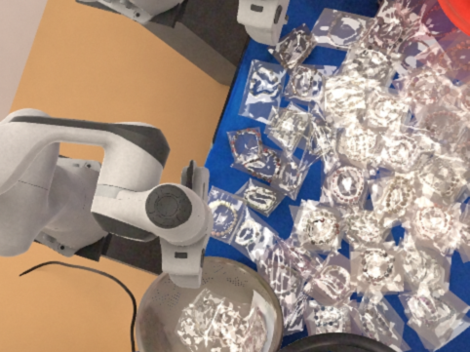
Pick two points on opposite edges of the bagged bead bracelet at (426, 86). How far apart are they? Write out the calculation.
True size ≈ 6.3 cm
Opposite edges: (426, 104), (427, 70)
Apparent size = √((427 − 426)² + (104 − 70)²) = 34 px
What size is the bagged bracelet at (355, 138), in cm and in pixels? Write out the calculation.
True size ≈ 7.4 cm
Opposite edges: (341, 133), (378, 148)
Apparent size = √((378 − 341)² + (148 − 133)²) = 40 px
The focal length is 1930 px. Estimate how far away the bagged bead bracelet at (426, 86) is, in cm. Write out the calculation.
Distance from the camera = focal length × true size / apparent size = 1930 × 6.3 / 34 = 357.6 cm
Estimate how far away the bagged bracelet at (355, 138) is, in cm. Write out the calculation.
Distance from the camera = focal length × true size / apparent size = 1930 × 7.4 / 40 = 357.1 cm
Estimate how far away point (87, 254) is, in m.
3.584
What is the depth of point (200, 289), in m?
3.516
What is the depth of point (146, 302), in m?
3.466
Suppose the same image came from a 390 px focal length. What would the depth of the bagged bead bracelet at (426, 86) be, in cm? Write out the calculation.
Distance from the camera = focal length × true size / apparent size = 390 × 6.3 / 34 = 72.3 cm
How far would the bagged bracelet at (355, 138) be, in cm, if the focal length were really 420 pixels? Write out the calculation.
Distance from the camera = focal length × true size / apparent size = 420 × 7.4 / 40 = 77.7 cm
